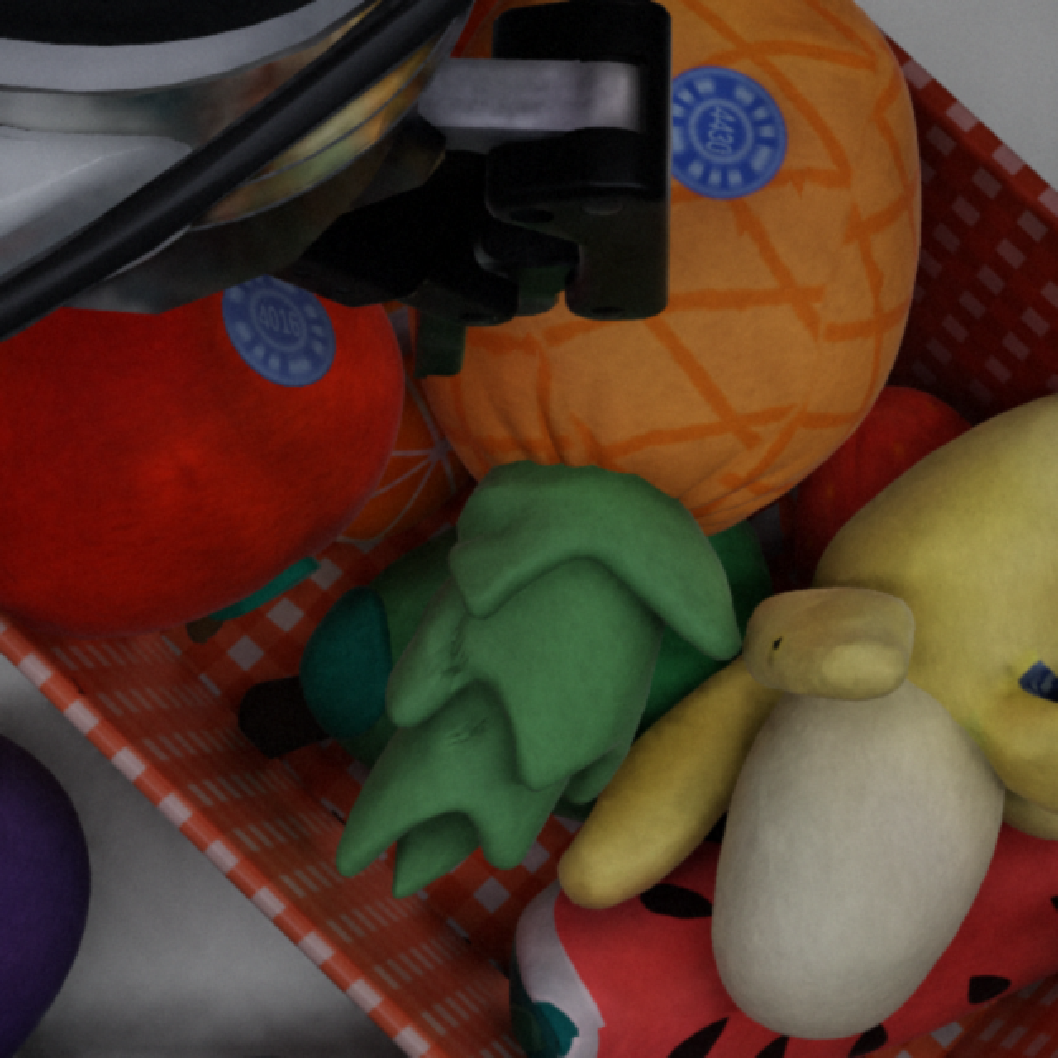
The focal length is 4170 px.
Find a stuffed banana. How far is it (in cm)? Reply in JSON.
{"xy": [865, 708], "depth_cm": 67.3}
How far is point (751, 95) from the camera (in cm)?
65.9
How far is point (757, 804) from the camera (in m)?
0.672
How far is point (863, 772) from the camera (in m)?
0.666
